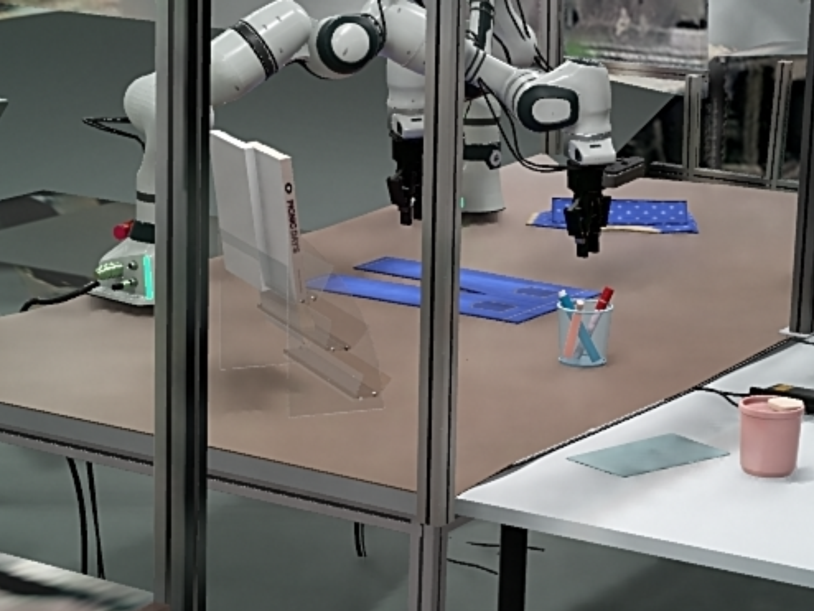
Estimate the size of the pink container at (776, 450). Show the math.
Physical span ≈ 12.3 cm
Opposite edges: (771, 395), (771, 477)
Span in pixels = 477 - 395 = 82 px
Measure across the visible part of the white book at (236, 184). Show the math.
Physical span ≈ 16.7 cm
Opposite edges: (230, 135), (243, 240)
Span in pixels = √((243 - 230)² + (240 - 135)²) = 106 px
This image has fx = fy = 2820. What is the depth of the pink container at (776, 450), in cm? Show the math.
Distance = focal length × physical span / span in pixels = 2820 × 12.3 / 82 = 423.0 cm
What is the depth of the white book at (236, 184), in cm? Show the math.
Distance = focal length × physical span / span in pixels = 2820 × 16.7 / 106 = 444.3 cm
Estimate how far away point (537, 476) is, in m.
4.08
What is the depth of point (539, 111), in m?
5.09
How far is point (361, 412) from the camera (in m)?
4.38
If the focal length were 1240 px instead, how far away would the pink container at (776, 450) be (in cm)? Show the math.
Distance = focal length × physical span / span in pixels = 1240 × 12.3 / 82 = 186.0 cm
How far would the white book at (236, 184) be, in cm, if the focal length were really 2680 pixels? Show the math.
Distance = focal length × physical span / span in pixels = 2680 × 16.7 / 106 = 422.2 cm
